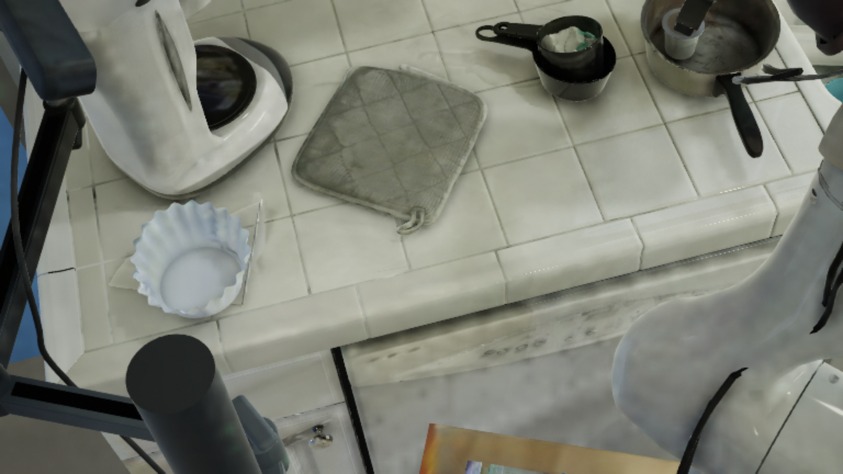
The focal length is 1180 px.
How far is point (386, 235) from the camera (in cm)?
132.6
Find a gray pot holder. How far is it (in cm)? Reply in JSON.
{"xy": [382, 124], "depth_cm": 139.5}
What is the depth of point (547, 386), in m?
1.522
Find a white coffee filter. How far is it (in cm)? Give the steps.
Position in the image: (165, 266)
Opposite edges: (132, 242), (251, 263)
Apparent span = √((251 − 132)² + (263 − 242)²) = 121 px
Actual span ≈ 13.1 cm
Distance from the camera = focal length × actual span / apparent span = 1180 × 13.1 / 121 = 127.8 cm
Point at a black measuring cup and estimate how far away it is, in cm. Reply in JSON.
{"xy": [571, 87], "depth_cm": 137.6}
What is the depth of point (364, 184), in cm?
135.1
